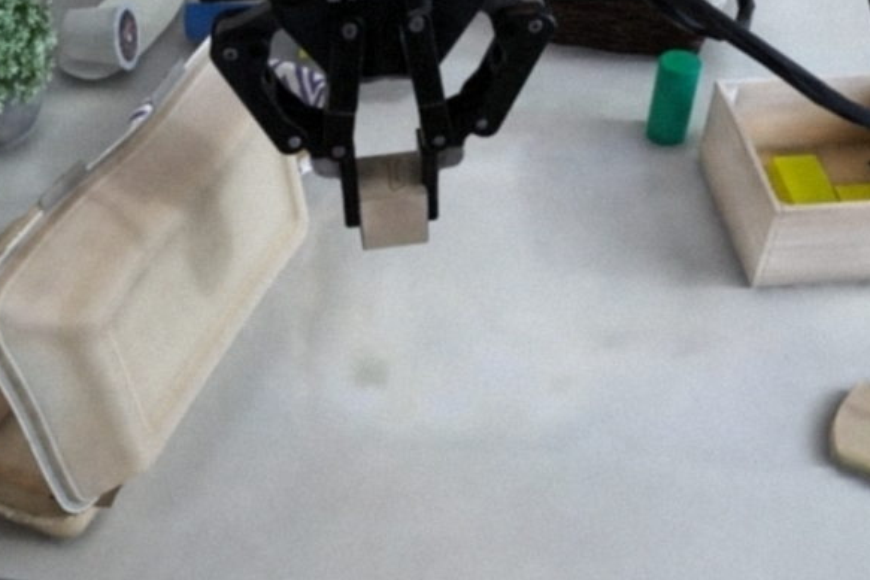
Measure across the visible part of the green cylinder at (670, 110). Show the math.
True span ≈ 6.6 cm
Edges: (663, 146), (682, 51)
Apparent span = √((682 - 663)² + (146 - 51)²) = 97 px
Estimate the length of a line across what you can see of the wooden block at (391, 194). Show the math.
True span ≈ 4.1 cm
Edges: (386, 153), (397, 245)
Apparent span = √((397 - 386)² + (245 - 153)²) = 93 px
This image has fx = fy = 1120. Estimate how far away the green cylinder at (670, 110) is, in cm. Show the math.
Depth = focal length × true span / apparent span = 1120 × 6.6 / 97 = 76.2 cm
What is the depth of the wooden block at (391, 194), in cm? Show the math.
Depth = focal length × true span / apparent span = 1120 × 4.1 / 93 = 49.4 cm
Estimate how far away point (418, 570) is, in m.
0.57
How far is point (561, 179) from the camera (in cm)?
77.3
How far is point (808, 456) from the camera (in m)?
0.61
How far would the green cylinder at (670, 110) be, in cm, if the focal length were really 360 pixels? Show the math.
Depth = focal length × true span / apparent span = 360 × 6.6 / 97 = 24.5 cm
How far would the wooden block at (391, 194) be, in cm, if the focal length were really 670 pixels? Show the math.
Depth = focal length × true span / apparent span = 670 × 4.1 / 93 = 29.5 cm
